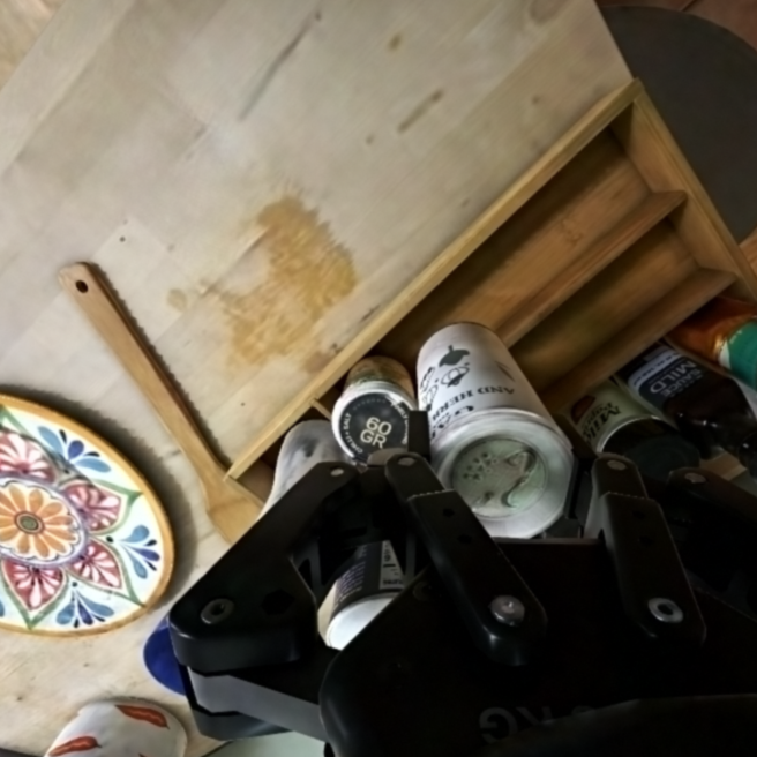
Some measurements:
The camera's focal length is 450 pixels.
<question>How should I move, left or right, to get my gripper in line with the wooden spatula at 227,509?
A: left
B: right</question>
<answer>A: left</answer>
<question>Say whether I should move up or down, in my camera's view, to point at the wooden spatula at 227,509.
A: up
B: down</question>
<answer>B: down</answer>
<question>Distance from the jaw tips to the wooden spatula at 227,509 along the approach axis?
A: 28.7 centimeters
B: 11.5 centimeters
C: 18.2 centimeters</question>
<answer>C: 18.2 centimeters</answer>
